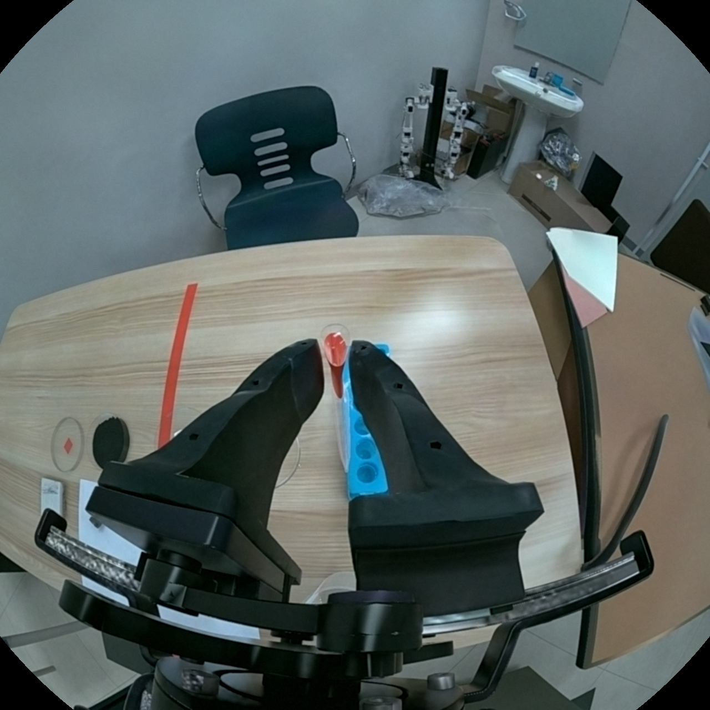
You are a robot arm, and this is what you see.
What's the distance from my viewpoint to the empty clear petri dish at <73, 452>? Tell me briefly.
Estimated at 33.5 centimeters.
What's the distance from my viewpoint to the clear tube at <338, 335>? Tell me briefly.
Estimated at 9.8 centimeters.
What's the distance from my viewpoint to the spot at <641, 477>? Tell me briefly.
Estimated at 26.0 centimeters.
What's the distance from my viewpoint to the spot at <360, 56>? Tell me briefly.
Estimated at 92.7 centimeters.
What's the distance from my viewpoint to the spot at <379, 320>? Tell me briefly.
Estimated at 42.1 centimeters.
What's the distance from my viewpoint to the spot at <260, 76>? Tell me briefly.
Estimated at 77.1 centimeters.
